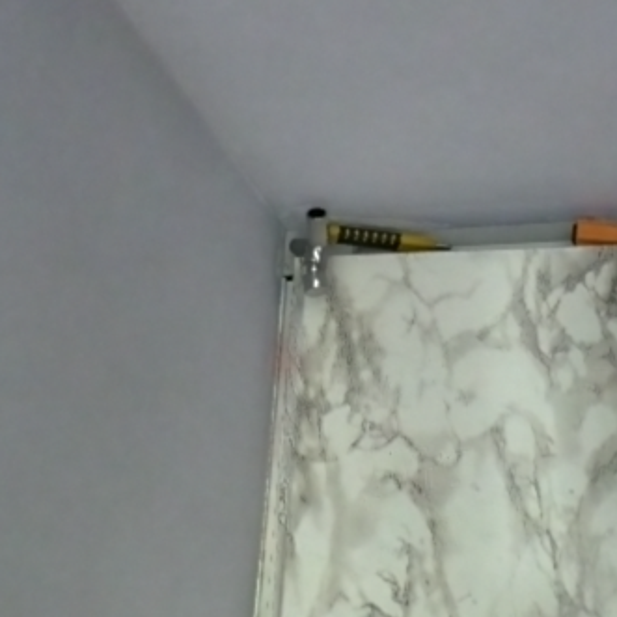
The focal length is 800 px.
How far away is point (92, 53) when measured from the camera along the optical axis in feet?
1.587

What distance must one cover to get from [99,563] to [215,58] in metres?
0.323

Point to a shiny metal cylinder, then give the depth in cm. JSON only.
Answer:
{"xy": [312, 289], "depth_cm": 79.0}

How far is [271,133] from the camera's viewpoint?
66.2cm

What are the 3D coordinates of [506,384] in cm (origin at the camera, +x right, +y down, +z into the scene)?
(18.5, 6.9, 74.2)

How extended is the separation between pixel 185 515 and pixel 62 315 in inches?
8.41

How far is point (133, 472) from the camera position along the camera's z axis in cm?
54.4

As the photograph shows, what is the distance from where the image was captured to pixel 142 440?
0.555m

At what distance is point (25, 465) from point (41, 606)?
0.243 ft

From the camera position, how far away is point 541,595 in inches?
27.12

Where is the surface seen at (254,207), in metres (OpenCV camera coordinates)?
(-0.047, -0.097, 0.761)

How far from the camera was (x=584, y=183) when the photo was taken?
720mm

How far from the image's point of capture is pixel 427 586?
715mm

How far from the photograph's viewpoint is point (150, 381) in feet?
1.845

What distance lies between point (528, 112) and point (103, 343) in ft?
1.138
